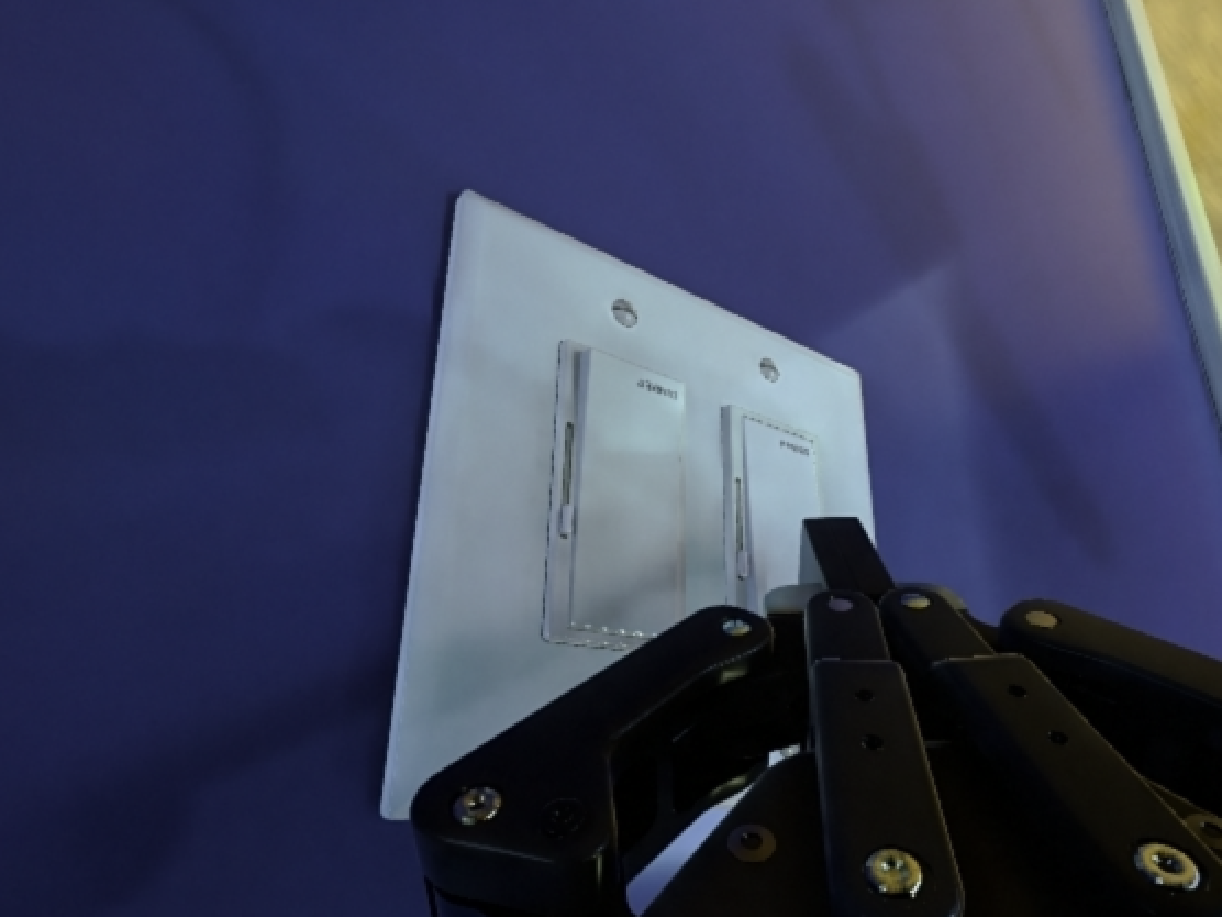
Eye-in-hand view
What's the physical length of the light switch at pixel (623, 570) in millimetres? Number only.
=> 60
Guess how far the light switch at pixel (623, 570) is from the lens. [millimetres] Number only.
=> 157
